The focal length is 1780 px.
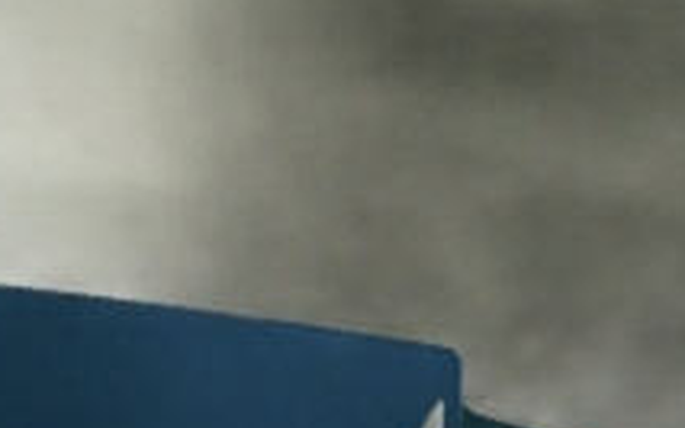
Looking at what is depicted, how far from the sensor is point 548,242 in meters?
0.316

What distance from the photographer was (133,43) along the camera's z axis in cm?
27.6

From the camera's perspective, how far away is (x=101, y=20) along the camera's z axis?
0.892 ft

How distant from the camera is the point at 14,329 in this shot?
0.155m

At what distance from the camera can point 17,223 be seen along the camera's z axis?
32.0 cm

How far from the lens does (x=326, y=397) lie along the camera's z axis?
15.5 cm

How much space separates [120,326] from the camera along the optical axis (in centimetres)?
15.6

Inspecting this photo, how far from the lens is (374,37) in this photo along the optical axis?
0.896ft

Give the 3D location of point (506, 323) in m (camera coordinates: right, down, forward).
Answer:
(0.031, 0.021, 0.336)

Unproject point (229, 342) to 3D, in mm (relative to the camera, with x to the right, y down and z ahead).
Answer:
(-10, 11, 157)

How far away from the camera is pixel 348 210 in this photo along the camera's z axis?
12.27 inches

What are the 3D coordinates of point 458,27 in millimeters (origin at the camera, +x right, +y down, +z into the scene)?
(18, -28, 271)
